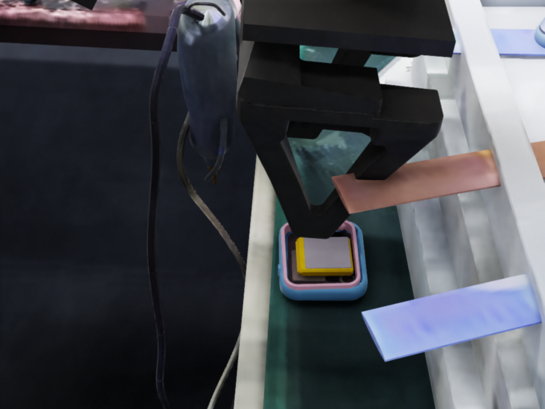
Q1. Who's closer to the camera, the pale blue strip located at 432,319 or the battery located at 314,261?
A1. pale blue strip

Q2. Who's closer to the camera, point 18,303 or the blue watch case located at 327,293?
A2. blue watch case located at 327,293

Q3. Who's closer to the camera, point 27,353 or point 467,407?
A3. point 467,407

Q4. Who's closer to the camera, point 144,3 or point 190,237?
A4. point 144,3

